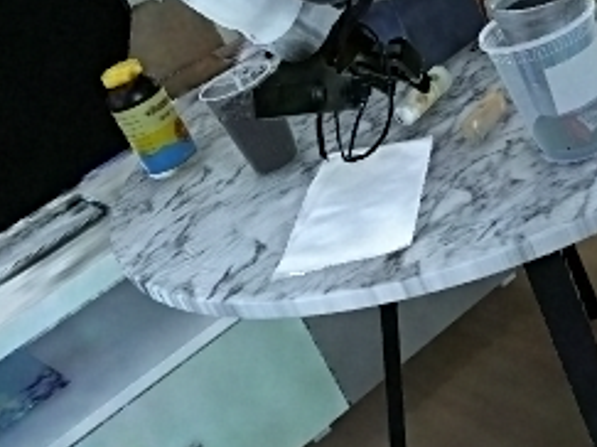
### Is the surface at <546, 192> farther from the camera than the white paper napkin at pixel <384, 180>?
Options: Yes | No
No

### Is the surface at <254, 6> farther from the camera than the surface at <11, 133>?
Options: No | Yes
No

### Is the surface at <409, 391> farther from the camera than the surface at <318, 35>?
Options: No | Yes
Yes

### Is the surface at <249, 219> farther from the camera than the surface at <143, 178>?
Options: No | Yes
No

### What's the length of the vector from the white paper napkin at pixel <384, 180> to the surface at <11, 133>?
Options: 929 millimeters | 161 millimeters | 289 millimeters | 518 millimeters
929 millimeters

### Compute the norm of the vector from the surface at <254, 6> to the surface at <318, 35>.
Options: 86 millimeters | 52 millimeters
86 millimeters

